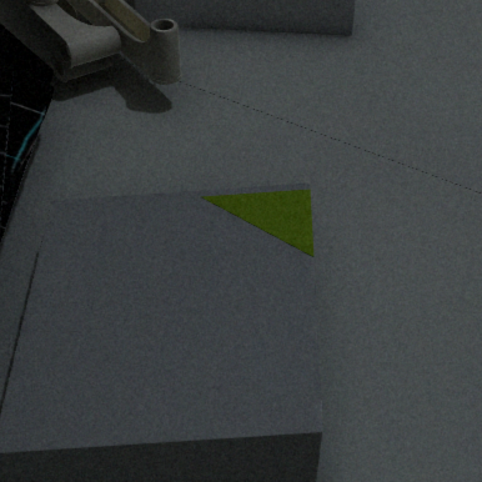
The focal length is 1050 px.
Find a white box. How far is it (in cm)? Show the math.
Position in the image: (196, 304)
Opposite edges: (17, 342), (318, 342)
Size in pixels = 318 - 17 = 301 px
True size ≈ 11.7 cm
Depth = focal length × true size / size in pixels = 1050 × 11.7 / 301 = 40.8 cm
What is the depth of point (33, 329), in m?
0.412
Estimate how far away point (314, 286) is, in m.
0.420
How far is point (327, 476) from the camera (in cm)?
40.4
